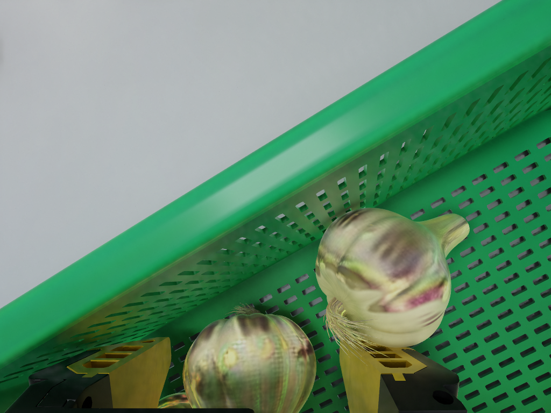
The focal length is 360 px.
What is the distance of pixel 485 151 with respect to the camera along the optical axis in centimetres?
18.6

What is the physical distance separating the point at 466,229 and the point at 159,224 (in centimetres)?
14.7

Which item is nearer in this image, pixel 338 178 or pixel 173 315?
pixel 338 178

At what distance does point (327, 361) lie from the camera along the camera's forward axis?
0.654 feet

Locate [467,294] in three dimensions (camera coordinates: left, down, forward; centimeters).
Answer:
(-10.1, 4.7, 18.9)

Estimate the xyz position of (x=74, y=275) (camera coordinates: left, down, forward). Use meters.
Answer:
(0.058, 0.020, 0.104)

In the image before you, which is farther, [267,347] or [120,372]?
[267,347]

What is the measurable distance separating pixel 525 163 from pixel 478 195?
0.028 meters

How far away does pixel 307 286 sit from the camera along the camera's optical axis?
20.0cm

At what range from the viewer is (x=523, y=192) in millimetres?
185

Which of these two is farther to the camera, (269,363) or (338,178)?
(269,363)

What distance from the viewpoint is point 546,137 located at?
183mm

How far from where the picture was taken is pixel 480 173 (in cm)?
18.7

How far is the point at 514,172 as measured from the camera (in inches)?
7.28

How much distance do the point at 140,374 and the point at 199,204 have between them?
0.293 feet

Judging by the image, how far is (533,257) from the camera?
185 mm

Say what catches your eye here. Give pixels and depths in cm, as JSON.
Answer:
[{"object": "pale yellow garlic bulb", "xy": [256, 367], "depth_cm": 14.6}]

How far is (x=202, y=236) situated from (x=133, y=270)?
23mm
